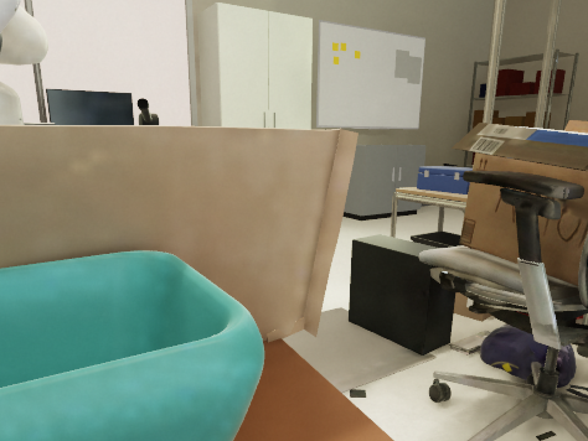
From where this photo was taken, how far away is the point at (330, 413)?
Roughly 46.5 centimetres.
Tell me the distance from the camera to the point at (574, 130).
The point at (574, 130) sits about 143.2 centimetres away.
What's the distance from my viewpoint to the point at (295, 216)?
The point at (295, 216) sits about 56.5 centimetres away.
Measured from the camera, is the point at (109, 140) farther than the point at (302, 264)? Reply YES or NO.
NO.
